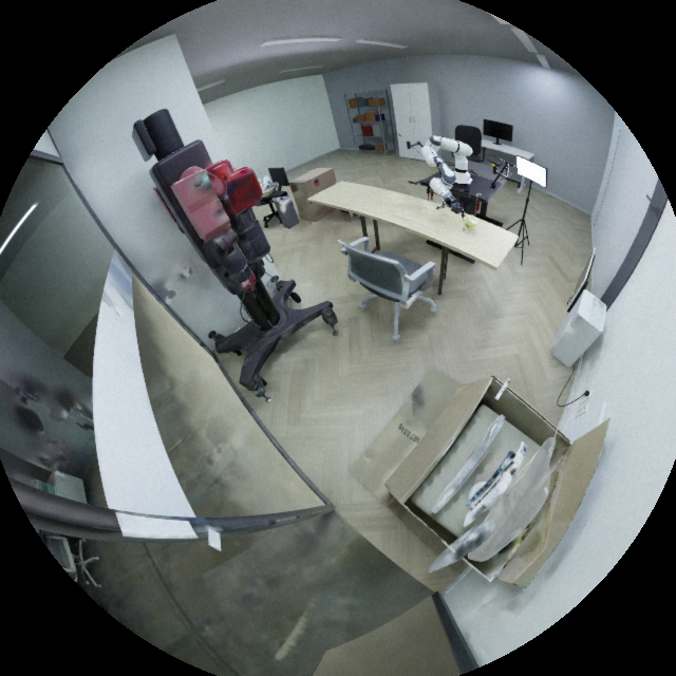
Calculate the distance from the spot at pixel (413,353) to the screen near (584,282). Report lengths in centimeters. That's roughly 161 cm.
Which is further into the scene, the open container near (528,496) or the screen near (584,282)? The screen lies farther out.
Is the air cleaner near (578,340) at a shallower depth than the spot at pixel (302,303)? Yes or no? yes
